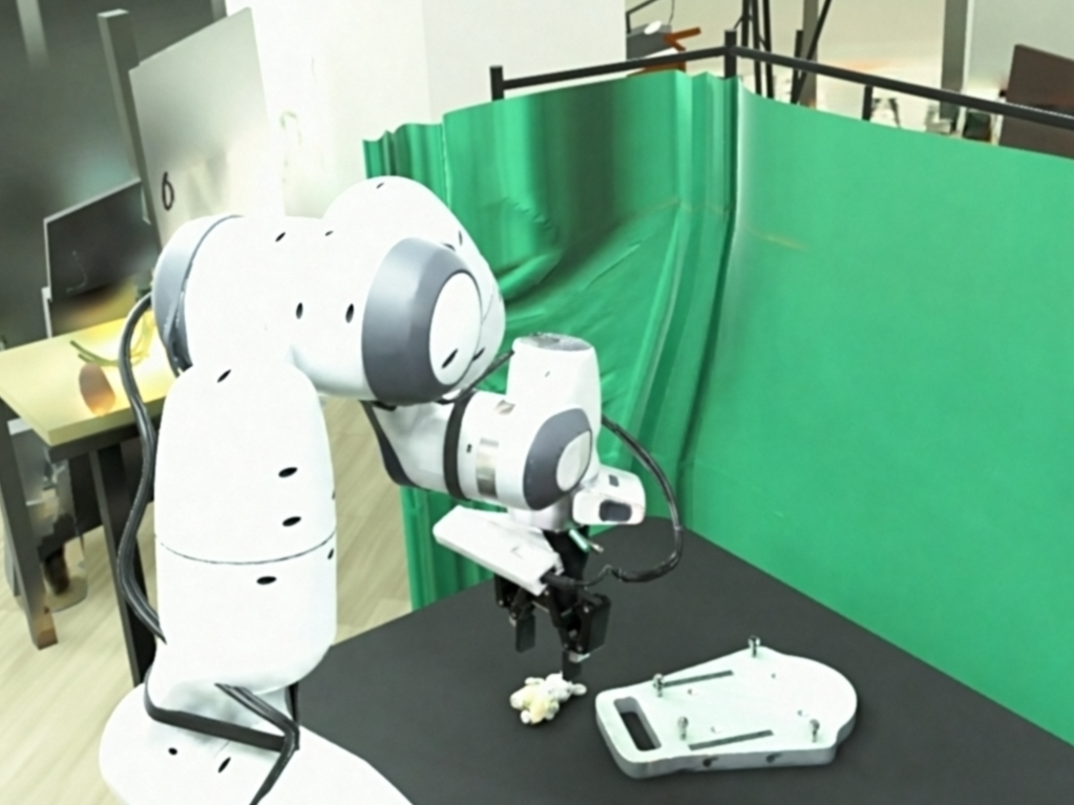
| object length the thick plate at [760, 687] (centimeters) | 29 |
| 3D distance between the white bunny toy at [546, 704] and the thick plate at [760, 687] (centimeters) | 24 |
